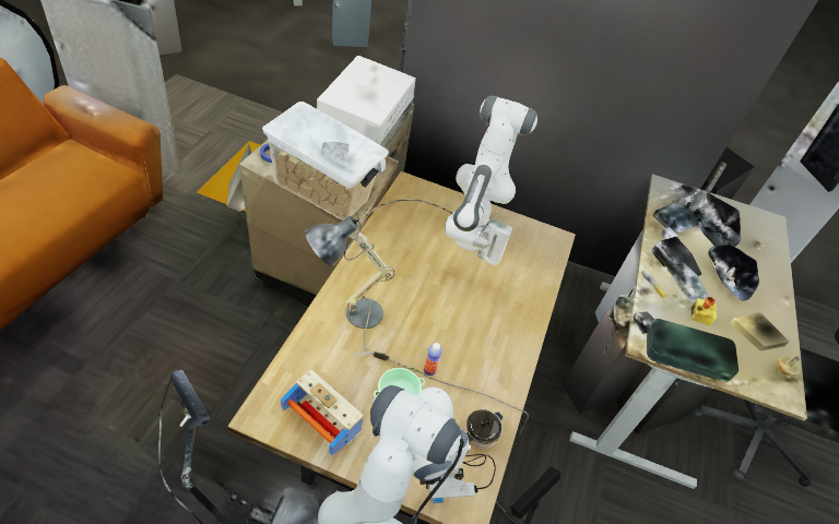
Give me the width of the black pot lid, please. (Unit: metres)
Approximately 0.12 m.
